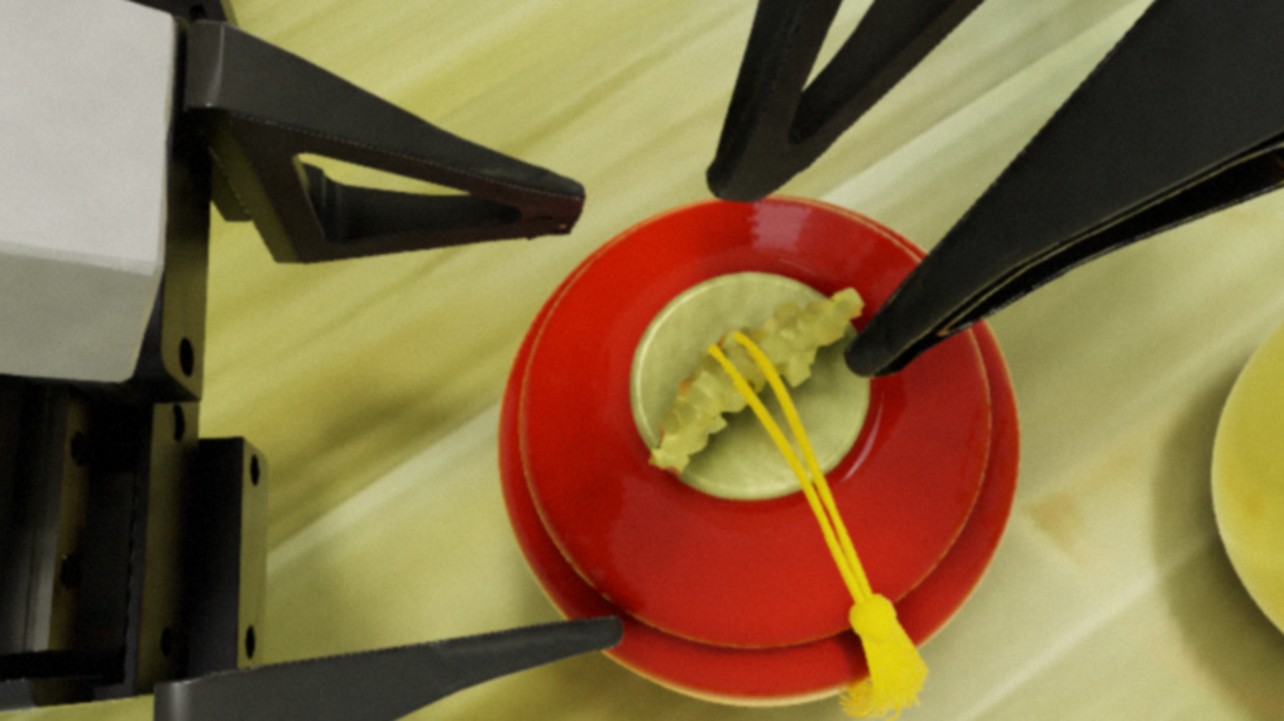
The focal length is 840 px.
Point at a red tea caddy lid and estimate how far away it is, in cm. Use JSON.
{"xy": [831, 488], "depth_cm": 16.2}
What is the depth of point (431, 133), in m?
0.170
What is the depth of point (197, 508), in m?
0.169
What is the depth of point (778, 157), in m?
0.139
